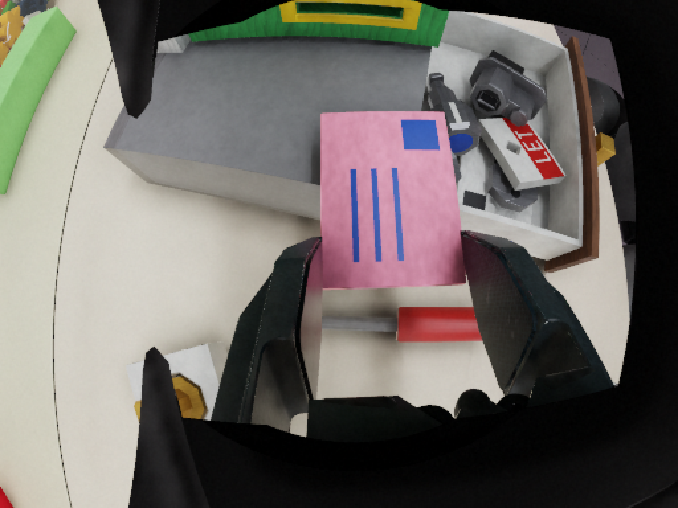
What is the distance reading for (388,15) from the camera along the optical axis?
0.440 feet

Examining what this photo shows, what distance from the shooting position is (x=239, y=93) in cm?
14.9

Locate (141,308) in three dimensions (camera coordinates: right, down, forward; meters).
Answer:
(-0.115, 0.032, 0.179)

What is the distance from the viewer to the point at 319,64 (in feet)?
0.50

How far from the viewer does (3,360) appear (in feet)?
0.56

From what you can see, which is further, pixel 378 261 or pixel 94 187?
pixel 94 187

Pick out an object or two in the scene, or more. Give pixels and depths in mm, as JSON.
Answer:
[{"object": "card", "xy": [400, 241], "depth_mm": 109}, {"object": "lettered rectangular block", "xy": [529, 154], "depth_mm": 164}, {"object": "grey mechanical component", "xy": [506, 98], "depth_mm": 164}]

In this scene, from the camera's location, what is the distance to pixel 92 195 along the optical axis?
0.639ft

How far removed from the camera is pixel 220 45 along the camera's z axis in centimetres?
15.6

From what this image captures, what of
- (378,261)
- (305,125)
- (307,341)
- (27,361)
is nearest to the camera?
(307,341)

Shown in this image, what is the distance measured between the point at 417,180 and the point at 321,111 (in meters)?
0.06

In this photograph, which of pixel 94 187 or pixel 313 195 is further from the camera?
pixel 94 187

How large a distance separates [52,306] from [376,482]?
25.8 cm

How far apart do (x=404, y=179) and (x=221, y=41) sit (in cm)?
13.1

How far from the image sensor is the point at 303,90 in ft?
0.48

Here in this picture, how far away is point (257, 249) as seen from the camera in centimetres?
18.5

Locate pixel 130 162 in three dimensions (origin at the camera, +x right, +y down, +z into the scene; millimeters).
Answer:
(-112, -50, 160)

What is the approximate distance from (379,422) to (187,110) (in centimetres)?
16.4
